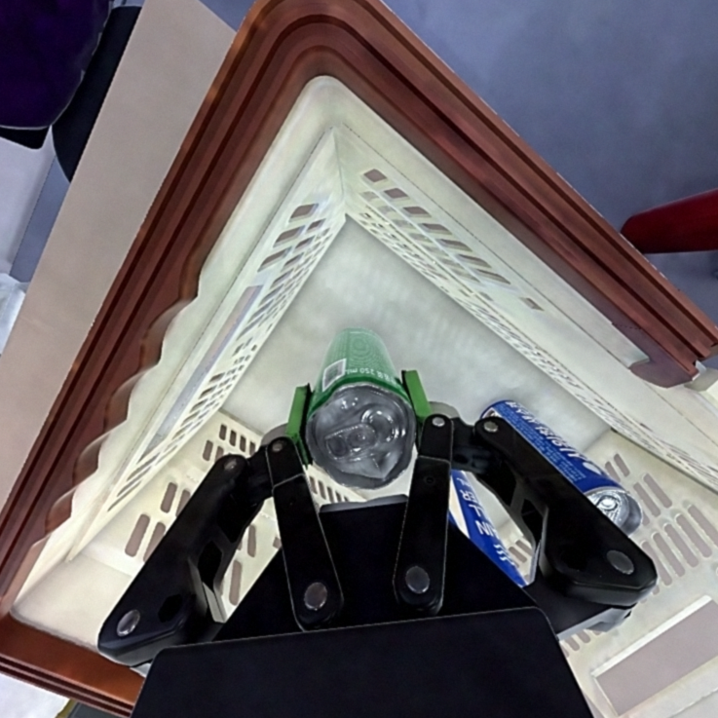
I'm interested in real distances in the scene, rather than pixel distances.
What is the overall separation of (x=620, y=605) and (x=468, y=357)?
0.763 feet

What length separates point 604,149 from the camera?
99.3 cm

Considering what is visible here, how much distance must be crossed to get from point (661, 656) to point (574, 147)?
136.2cm

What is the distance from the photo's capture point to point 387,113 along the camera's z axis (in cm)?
6.5

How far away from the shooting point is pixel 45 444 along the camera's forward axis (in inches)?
3.36

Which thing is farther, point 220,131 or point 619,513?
point 619,513

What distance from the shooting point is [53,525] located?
0.314ft

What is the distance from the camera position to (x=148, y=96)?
229 mm

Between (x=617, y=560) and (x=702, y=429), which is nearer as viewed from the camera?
(x=617, y=560)

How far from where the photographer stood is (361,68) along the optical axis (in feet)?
0.19

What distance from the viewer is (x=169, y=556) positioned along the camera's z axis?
3.39 inches

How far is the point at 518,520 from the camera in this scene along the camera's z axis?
101mm

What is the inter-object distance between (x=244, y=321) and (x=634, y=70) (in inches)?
62.06

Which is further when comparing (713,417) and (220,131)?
(713,417)

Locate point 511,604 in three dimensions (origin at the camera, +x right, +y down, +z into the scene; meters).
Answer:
(0.037, 0.059, 0.069)

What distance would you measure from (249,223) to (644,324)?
0.384 ft

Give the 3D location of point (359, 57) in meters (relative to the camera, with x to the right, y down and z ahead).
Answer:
(0.000, -0.065, 0.059)

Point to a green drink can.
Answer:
[371, 424]
